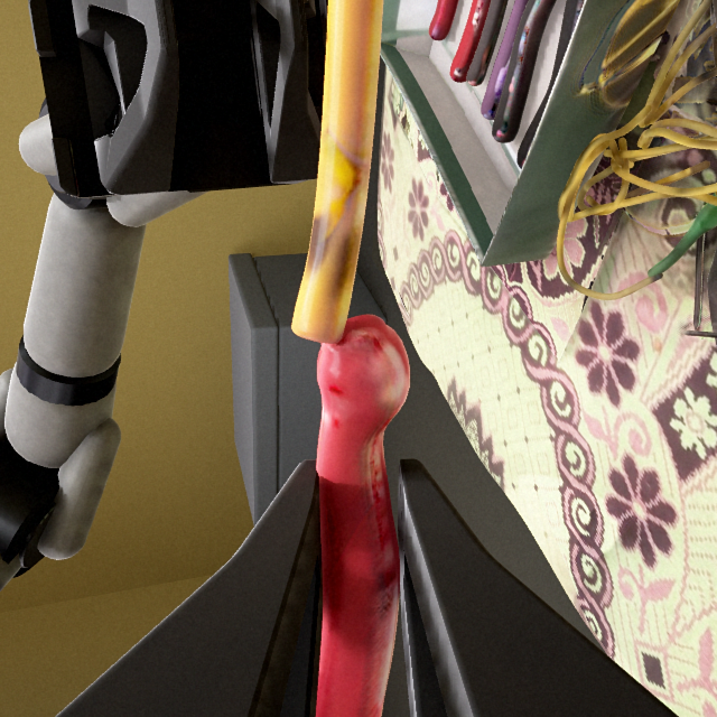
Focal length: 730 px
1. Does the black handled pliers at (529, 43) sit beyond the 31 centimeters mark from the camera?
Yes
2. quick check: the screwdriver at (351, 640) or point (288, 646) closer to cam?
Point (288, 646).
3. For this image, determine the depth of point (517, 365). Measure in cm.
Roughly 49.3 centimeters from the viewpoint.
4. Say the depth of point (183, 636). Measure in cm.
Roughly 6.6 centimeters from the viewpoint.
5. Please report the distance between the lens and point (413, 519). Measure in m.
Estimated at 0.091 meters.
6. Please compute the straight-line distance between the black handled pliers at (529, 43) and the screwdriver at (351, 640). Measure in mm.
They're about 381 millimeters apart.
